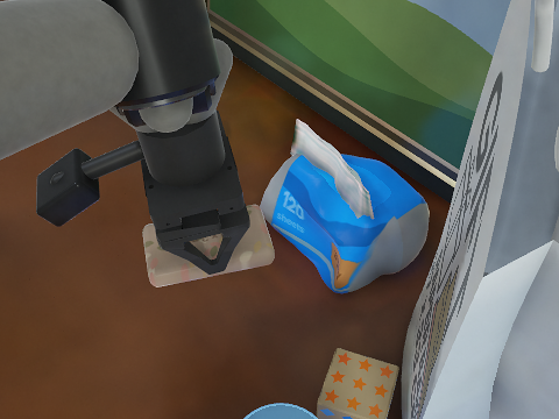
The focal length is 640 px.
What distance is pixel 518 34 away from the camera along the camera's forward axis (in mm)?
375

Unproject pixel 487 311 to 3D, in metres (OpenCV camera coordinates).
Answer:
(0.084, 0.041, 0.260)

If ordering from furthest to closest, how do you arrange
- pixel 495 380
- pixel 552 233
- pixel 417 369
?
pixel 552 233
pixel 417 369
pixel 495 380

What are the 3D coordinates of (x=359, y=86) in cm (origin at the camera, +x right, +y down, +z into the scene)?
(9.4, -14.5, 75.9)

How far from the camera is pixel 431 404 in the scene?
1.042ft

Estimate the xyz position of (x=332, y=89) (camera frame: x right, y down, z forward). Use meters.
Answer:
(0.066, -0.149, 0.796)

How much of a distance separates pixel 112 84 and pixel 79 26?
0.027m

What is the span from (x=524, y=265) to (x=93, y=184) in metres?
0.309

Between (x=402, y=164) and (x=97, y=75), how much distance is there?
53.2 centimetres

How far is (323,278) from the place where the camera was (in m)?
0.649

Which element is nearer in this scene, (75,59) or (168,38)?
(75,59)

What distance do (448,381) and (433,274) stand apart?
9.50 inches

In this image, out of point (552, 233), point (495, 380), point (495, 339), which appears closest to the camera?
point (495, 339)

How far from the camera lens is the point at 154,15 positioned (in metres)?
0.290

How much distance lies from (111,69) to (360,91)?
523 millimetres

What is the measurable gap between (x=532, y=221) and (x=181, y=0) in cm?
40.1

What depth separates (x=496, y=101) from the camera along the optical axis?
0.414 m

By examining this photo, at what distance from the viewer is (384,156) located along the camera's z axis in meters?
0.766

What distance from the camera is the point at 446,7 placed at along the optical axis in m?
0.626

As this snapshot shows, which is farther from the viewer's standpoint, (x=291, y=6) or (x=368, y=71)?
(x=291, y=6)

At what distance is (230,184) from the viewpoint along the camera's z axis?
450 millimetres

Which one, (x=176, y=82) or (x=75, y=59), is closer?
(x=75, y=59)

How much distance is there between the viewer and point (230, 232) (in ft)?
1.528
